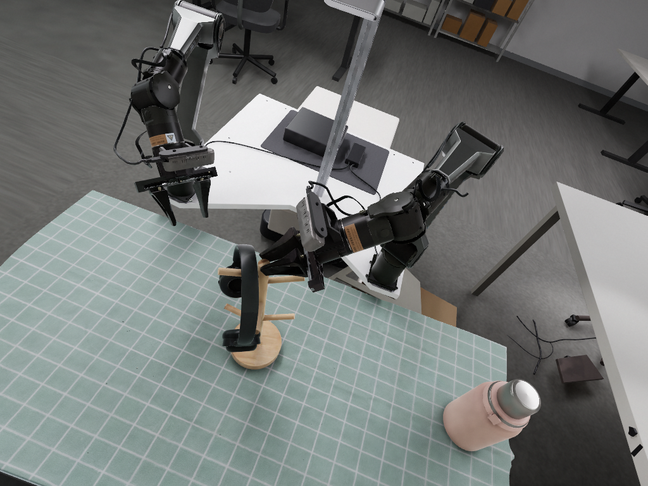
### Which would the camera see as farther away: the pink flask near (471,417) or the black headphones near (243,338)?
It would be the pink flask.

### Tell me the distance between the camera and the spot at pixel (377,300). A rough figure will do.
It's 97 cm away.

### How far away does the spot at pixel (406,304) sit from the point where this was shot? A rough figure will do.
The spot at pixel (406,304) sits about 124 cm away.

